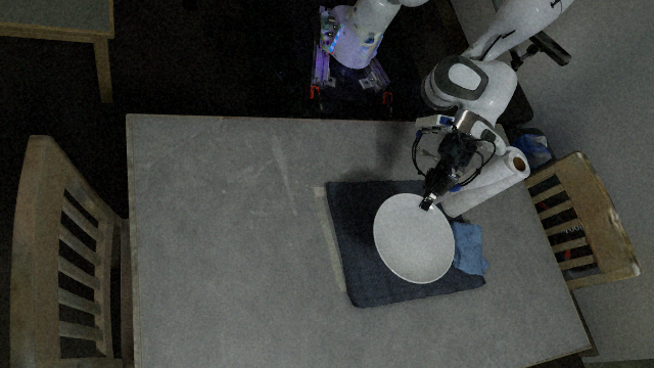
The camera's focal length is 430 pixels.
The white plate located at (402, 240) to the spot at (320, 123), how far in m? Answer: 0.466 m.
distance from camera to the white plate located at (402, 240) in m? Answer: 0.904 m.
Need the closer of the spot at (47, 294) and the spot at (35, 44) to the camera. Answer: The spot at (47, 294).
